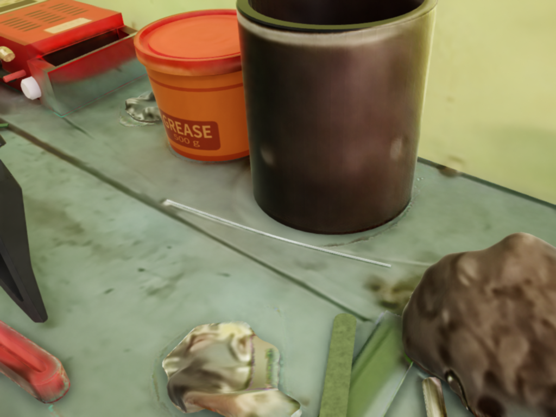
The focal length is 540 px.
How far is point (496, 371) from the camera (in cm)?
24.4
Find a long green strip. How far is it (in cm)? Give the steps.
Pixel: (337, 361)
Edge pixels: (327, 364), (351, 367)
Span in the image = √((351 − 327)² + (367 − 364)²) = 24 px
Physical span ≈ 1.2 cm
Distance from the camera = focal length × physical span / span in the image = 540 × 1.2 / 24 = 27.0 cm
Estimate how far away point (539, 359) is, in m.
0.24
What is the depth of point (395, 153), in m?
0.34
